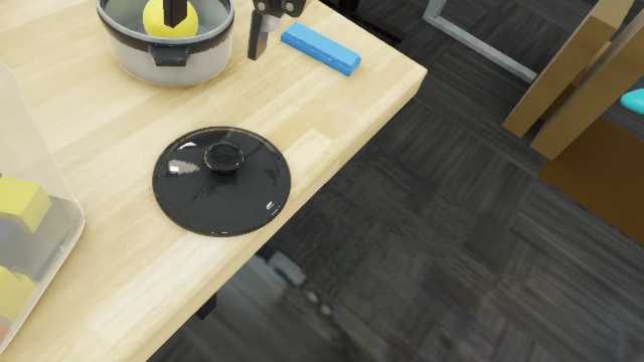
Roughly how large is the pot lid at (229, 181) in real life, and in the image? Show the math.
True size ≈ 11.8 cm
Endpoints: (152, 181), (291, 181)
Size in pixels = 291 - 152 = 139 px
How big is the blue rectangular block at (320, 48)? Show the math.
True size ≈ 9.6 cm
Endpoints: (285, 29), (356, 67)
Size in pixels = √((356 - 285)² + (67 - 29)²) = 81 px
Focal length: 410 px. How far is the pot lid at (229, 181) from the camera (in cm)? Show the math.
Depth = focal length × true size / size in pixels = 410 × 11.8 / 139 = 34.8 cm
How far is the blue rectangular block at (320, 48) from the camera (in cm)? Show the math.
Depth = focal length × true size / size in pixels = 410 × 9.6 / 81 = 48.6 cm
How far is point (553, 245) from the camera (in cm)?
139.2
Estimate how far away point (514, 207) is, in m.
1.454
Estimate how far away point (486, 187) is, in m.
1.482
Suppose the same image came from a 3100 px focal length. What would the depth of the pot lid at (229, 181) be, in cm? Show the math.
Depth = focal length × true size / size in pixels = 3100 × 11.8 / 139 = 263.2 cm
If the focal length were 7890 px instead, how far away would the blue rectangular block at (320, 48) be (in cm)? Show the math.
Depth = focal length × true size / size in pixels = 7890 × 9.6 / 81 = 935.1 cm
